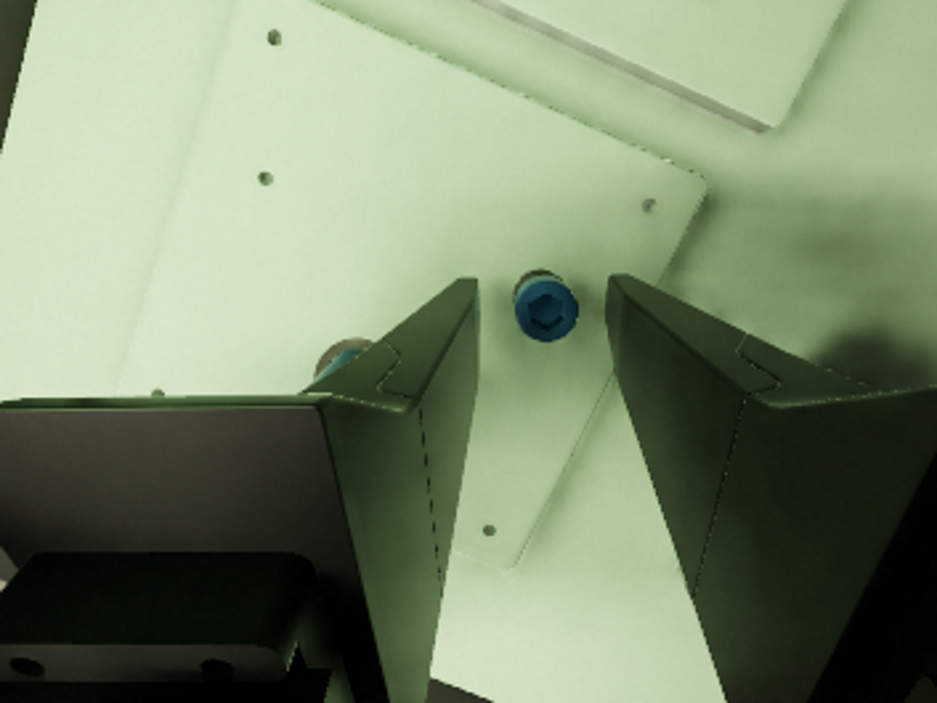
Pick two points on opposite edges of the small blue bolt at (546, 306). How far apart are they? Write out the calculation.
Actual size ≈ 1.3 cm
Endpoints: (546, 276), (546, 341)
Size in pixels = 341 − 276 = 65 px
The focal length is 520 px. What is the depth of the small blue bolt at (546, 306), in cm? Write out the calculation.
Distance from the camera = focal length × actual size / size in pixels = 520 × 1.3 / 65 = 10.4 cm
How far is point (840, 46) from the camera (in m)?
0.12
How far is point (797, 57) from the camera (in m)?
0.11
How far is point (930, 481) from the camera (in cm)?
3.6
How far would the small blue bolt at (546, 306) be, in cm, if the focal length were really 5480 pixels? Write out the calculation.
Distance from the camera = focal length × actual size / size in pixels = 5480 × 1.3 / 65 = 109.6 cm
